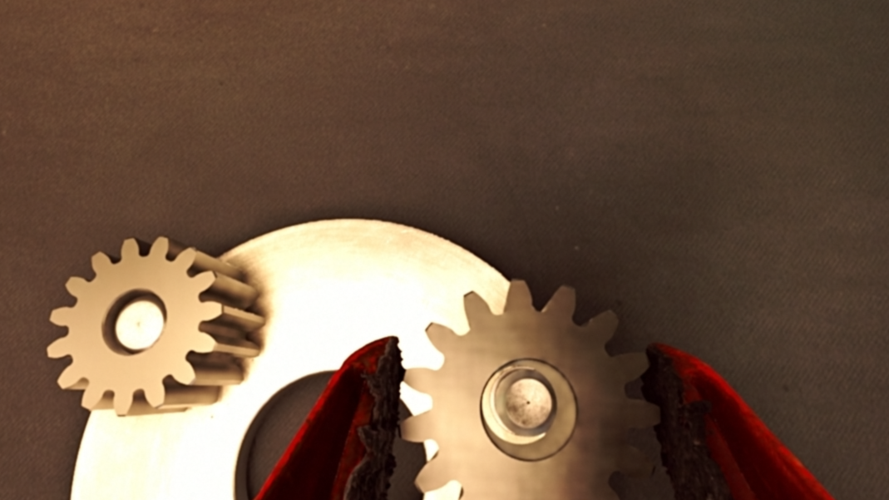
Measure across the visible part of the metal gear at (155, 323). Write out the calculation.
Actual size ≈ 4.2 cm
Opposite edges: (151, 244), (160, 414)
Size in the image = sqrt((160 - 151)^2 + (414 - 244)^2) = 170 px
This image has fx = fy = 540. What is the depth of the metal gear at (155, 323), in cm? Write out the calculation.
Distance from the camera = focal length * actual size / size in the image = 540 * 4.2 / 170 = 13.3 cm
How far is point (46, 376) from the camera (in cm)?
16.0
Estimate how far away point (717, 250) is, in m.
0.16
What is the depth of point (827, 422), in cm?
14.6
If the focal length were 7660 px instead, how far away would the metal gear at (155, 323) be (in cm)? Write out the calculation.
Distance from the camera = focal length * actual size / size in the image = 7660 * 4.2 / 170 = 189.2 cm
